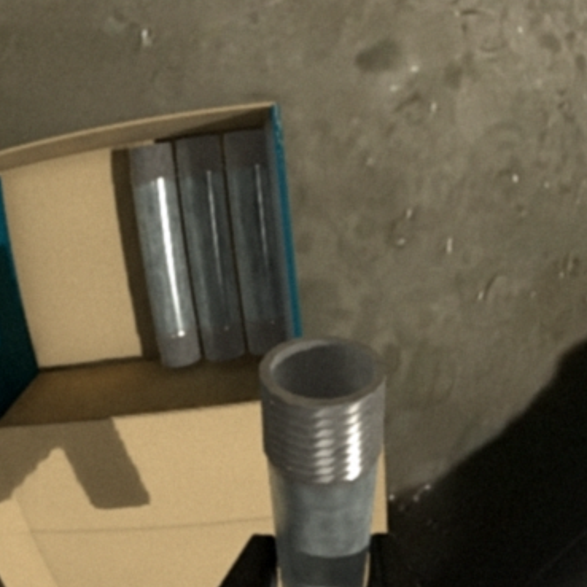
**Any idea how far the spot at <11, 586> is from the silver pipe at <306, 433>?**
22.5 centimetres.

**What distance is the spot at <306, 583> from the camera at?**
8.3 centimetres.

**hey which is further back, the spot at <365, 415> or the spot at <11, 586>**
The spot at <11, 586>.

**From the camera's point of view, is the silver pipe at <306, 433> more than 5 centimetres away? (yes/no)**
Yes.

**Depth-wise, which is further back, the spot at <349, 478> or the spot at <223, 199>?**
The spot at <223, 199>.

**Can you tell how far the spot at <113, 274> is from the camera?**
22.5 centimetres.

**From this vantage point, how far off is the spot at <264, 384>?**
6.8 centimetres.

